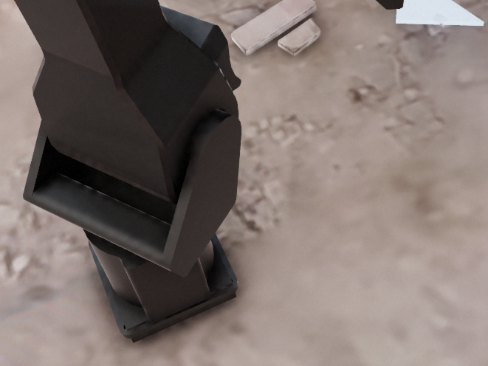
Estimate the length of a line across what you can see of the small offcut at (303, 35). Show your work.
Real size ≈ 2.7 cm
Edges: (284, 49), (317, 26)
Size in the image = sqrt((317 - 284)^2 + (49 - 26)^2) = 40 px
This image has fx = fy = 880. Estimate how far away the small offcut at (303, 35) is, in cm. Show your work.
Depth = focal length * real size / size in the image = 880 * 2.7 / 40 = 59.4 cm
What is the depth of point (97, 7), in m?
0.304
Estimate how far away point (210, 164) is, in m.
0.380
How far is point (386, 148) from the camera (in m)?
0.520
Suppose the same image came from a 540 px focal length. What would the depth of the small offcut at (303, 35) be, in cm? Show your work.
Depth = focal length * real size / size in the image = 540 * 2.7 / 40 = 36.5 cm
